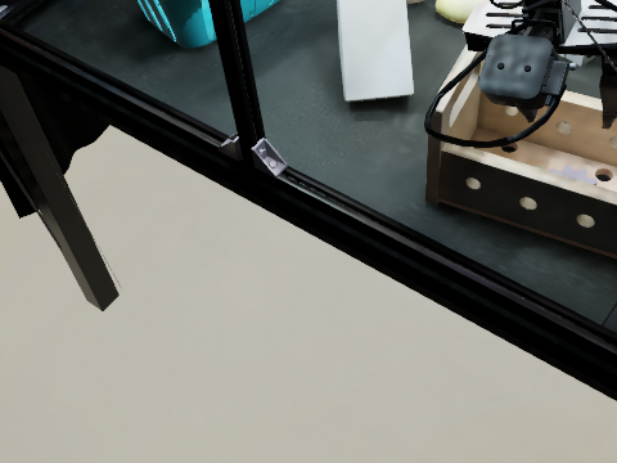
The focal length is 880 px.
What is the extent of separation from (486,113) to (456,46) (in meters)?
0.149

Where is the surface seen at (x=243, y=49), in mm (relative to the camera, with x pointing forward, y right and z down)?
(800, -59, -166)

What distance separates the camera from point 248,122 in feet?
2.823

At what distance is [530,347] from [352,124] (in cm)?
30.2

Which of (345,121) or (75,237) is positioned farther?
(75,237)

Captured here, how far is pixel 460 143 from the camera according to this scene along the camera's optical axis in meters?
0.656

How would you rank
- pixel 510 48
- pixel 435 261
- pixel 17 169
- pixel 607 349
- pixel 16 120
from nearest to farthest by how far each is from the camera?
pixel 510 48
pixel 607 349
pixel 435 261
pixel 16 120
pixel 17 169

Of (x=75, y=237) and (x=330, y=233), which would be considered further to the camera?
(x=75, y=237)

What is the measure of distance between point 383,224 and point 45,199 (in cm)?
81.4

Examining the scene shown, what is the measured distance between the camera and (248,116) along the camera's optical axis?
2.805 ft

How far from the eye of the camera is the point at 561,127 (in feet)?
2.895

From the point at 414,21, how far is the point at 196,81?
0.272 meters

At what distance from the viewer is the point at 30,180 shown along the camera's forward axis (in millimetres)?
1461

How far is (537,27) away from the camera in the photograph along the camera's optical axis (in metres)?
0.668

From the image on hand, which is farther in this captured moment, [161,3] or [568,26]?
[161,3]

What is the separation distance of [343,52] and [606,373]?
418mm

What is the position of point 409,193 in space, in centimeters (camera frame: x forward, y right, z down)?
(89.7, 10.2, -3.9)

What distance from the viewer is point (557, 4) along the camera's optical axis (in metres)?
0.662

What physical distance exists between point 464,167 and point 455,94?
0.231 ft

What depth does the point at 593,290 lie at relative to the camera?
0.808 m

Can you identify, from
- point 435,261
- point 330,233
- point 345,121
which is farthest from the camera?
point 345,121

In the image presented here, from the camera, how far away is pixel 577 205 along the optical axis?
2.595 feet

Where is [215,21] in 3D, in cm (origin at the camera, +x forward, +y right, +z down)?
(77.3, -8.2, -18.6)
